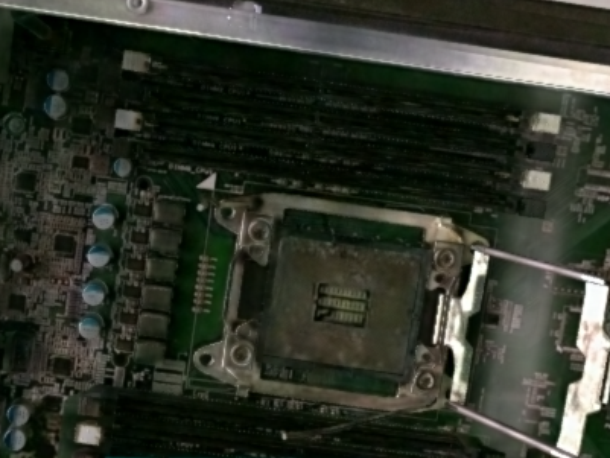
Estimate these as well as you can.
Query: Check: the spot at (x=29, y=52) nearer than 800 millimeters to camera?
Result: Yes.
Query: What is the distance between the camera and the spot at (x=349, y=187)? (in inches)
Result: 14.6 inches.
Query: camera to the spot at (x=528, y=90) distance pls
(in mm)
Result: 378 millimeters.
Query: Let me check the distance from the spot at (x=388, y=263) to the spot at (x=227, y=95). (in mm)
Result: 87 millimeters.
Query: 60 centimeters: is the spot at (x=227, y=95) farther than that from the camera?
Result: No.
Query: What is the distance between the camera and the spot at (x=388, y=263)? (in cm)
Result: 37.7 centimeters.
